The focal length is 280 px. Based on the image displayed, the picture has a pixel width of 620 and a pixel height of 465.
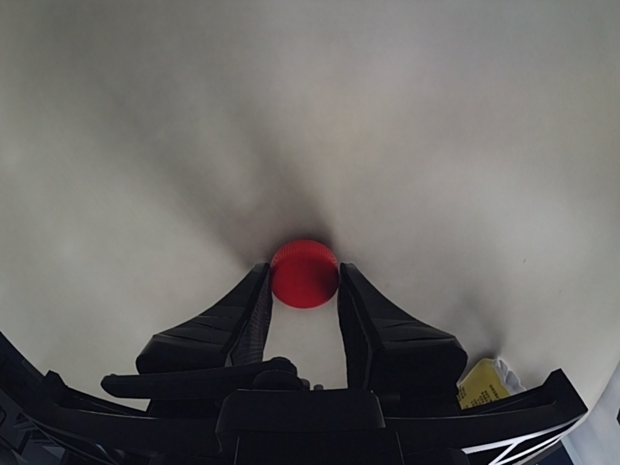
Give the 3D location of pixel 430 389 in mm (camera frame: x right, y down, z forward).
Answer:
(31, 41, 61)

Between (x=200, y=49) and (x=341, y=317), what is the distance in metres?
0.122

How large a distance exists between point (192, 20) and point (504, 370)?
287 mm

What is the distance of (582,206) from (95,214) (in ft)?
0.957

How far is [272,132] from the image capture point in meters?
0.107

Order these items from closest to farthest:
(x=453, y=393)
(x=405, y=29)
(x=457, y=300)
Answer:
(x=453, y=393), (x=405, y=29), (x=457, y=300)

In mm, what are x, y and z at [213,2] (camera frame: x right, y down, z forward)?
(-38, -91, 82)

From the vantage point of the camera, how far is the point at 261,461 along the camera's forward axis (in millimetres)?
22

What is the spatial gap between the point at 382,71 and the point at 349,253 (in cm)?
8.2

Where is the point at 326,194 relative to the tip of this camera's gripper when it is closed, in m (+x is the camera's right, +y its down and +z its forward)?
(0.010, -0.037, -0.007)

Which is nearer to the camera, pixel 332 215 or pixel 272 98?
pixel 272 98

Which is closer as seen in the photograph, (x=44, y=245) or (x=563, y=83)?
(x=563, y=83)

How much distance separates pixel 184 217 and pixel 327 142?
71 millimetres

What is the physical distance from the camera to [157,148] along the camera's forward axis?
0.348 feet

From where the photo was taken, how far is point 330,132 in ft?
0.355

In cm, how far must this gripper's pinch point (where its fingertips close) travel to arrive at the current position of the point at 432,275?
6.9

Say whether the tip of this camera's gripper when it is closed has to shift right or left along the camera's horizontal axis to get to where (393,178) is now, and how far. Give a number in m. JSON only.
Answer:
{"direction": "right", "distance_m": 0.038}

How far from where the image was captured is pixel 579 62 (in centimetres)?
8.8

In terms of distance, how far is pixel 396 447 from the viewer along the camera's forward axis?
0.077 feet

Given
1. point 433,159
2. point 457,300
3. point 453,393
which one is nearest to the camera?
point 453,393

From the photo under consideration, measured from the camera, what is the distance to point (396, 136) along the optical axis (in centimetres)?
10.9

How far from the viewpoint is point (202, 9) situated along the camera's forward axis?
3.26 inches

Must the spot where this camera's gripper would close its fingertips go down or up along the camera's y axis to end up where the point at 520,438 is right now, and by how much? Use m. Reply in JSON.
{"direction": "down", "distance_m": 0.022}

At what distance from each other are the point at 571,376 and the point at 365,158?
430 mm

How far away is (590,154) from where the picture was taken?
11.2 centimetres

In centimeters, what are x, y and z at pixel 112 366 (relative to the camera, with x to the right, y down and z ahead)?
(-15.3, 10.4, 16.7)
